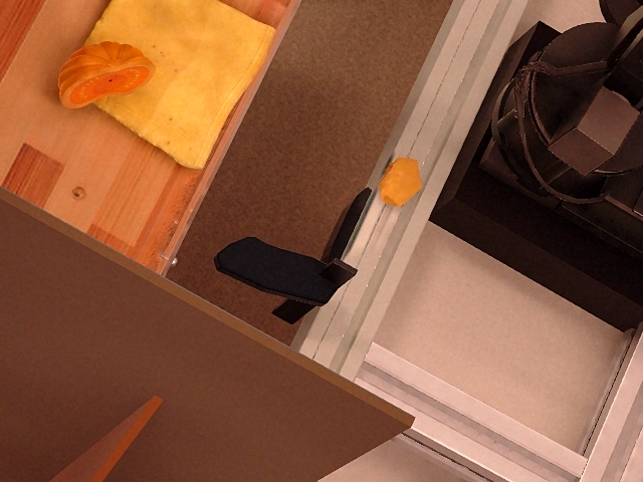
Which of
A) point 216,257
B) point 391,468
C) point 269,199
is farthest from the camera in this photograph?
point 269,199

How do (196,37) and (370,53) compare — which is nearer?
(196,37)

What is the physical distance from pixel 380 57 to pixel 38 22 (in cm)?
67.7

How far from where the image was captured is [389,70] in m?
2.45

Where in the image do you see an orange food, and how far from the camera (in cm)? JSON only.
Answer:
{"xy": [78, 86], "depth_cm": 176.2}

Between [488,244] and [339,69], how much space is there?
0.56 metres

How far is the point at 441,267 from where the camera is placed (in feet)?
6.25

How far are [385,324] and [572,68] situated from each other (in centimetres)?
22.1

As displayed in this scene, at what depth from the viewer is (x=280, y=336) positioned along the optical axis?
2357 mm

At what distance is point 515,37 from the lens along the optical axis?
1965 millimetres

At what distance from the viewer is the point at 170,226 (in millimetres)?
1802

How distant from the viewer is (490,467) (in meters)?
1.84

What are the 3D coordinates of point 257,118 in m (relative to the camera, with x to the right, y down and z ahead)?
(-0.053, -0.101, 2.400)

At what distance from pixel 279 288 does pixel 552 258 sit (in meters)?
0.20

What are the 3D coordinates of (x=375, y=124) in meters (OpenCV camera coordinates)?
(0.045, -0.098, 2.431)

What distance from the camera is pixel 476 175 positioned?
187.1 centimetres

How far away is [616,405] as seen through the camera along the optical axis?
1.87 meters

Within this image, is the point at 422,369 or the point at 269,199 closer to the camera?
the point at 422,369
